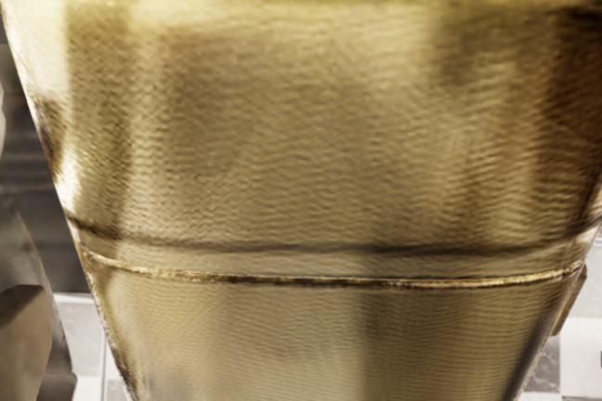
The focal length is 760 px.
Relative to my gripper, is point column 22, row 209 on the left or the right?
left
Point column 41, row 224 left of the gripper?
Yes.
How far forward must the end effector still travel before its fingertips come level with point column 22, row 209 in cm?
1.6
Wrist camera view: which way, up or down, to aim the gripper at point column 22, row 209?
up
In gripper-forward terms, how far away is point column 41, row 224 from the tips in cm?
1.8
